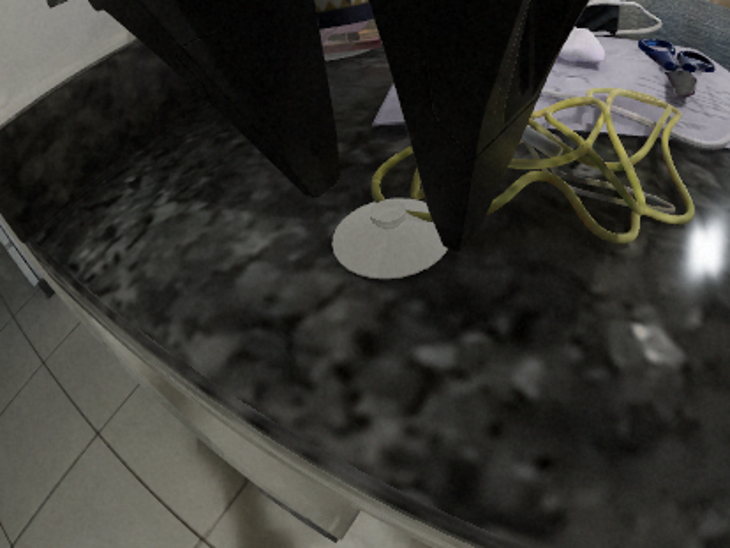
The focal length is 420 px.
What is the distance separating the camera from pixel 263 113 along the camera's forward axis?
3.50 inches

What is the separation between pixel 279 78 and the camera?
0.089 metres

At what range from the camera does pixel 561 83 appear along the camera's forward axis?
0.169 meters

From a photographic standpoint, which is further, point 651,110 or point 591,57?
point 591,57

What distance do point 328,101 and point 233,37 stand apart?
0.031 metres

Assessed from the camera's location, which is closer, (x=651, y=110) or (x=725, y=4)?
(x=651, y=110)

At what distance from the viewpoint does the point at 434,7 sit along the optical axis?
35 millimetres

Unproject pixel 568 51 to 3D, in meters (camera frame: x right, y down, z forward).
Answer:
(0.105, -0.116, 0.182)

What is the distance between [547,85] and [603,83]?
0.032 metres

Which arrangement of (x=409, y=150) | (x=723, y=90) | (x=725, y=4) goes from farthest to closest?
(x=725, y=4) → (x=723, y=90) → (x=409, y=150)

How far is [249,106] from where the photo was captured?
0.086 metres

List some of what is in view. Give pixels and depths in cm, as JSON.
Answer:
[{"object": "white disc", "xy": [372, 240], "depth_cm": 10.7}, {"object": "blue handled scissors", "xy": [683, 87], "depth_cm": 14.2}]

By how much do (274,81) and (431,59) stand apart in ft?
0.188

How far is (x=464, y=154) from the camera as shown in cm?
5.5

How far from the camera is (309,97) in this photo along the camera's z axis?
9.7cm

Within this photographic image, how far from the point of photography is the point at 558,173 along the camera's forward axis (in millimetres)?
118

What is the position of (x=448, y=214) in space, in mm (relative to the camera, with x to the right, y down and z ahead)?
(15, -11, 74)

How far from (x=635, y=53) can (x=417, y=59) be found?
252 mm
